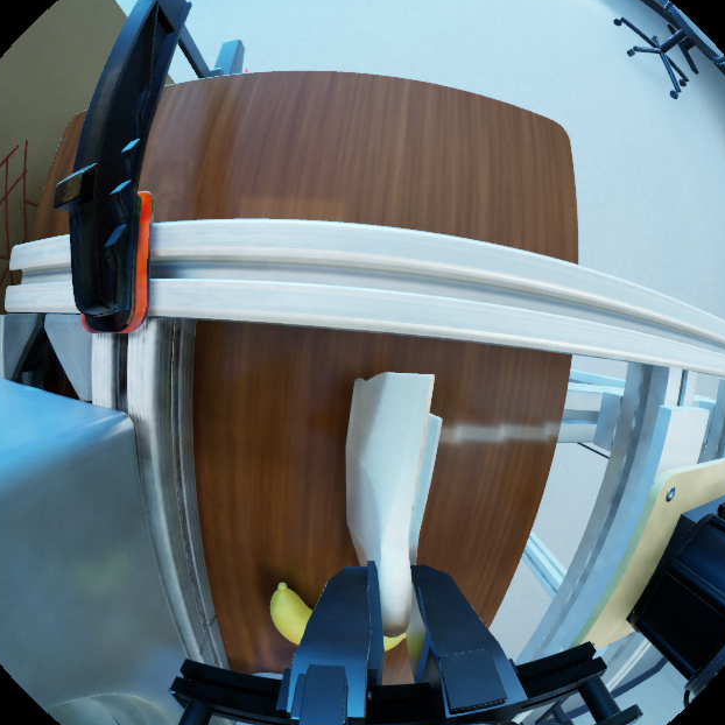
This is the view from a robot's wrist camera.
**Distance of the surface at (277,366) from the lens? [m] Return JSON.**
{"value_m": 0.15}

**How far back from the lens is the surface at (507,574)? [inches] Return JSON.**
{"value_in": 7}

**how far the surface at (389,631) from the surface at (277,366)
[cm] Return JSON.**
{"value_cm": 12}

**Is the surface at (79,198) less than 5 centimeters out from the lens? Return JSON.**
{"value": false}

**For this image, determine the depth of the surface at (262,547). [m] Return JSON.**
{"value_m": 0.16}

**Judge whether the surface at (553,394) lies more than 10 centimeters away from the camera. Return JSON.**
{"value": true}

